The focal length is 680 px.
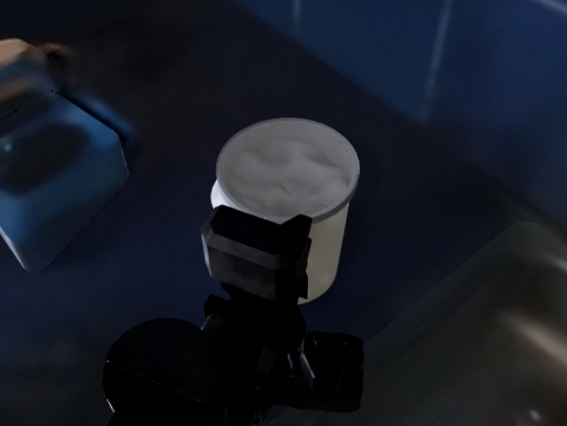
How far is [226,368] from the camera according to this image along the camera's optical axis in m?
0.412

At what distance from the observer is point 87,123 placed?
28.05 inches

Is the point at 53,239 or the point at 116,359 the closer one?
the point at 116,359

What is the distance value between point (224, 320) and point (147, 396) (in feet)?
0.379

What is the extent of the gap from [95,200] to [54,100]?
5.16 inches

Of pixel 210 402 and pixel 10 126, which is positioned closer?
pixel 210 402

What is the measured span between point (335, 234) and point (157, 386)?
0.265 metres

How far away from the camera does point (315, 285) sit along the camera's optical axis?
0.605m

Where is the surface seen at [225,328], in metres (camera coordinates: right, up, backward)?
(-0.037, -0.073, -0.429)

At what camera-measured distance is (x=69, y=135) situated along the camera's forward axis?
70.1 cm

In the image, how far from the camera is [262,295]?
16.18 inches

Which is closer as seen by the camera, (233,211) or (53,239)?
(233,211)

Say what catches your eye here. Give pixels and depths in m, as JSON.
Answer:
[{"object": "blue box", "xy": [72, 155], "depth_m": 0.682}]

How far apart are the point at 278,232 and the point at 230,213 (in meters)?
0.031

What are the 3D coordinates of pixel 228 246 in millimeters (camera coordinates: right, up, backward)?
(-32, -19, -392)

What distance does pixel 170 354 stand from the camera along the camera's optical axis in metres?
0.336

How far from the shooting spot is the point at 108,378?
33.0cm

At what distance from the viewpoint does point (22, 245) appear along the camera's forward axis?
0.618m
